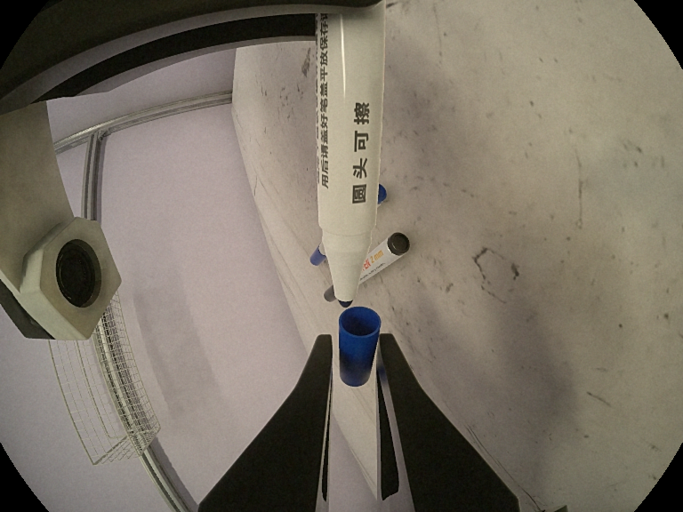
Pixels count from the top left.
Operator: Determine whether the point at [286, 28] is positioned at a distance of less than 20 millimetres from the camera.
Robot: No
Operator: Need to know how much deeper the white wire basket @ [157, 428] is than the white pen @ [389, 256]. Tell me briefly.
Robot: Around 167 millimetres deeper.
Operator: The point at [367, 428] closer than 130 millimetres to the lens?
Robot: No
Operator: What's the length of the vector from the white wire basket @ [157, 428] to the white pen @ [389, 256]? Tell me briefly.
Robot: Looks like 480 millimetres.
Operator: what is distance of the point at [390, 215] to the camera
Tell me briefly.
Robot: 155 millimetres from the camera.
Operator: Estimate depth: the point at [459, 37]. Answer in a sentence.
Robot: It's roughly 75 millimetres from the lens.
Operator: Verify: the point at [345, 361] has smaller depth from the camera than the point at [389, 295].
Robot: Yes
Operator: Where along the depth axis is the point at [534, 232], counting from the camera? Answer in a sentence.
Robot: It's roughly 79 millimetres from the lens.
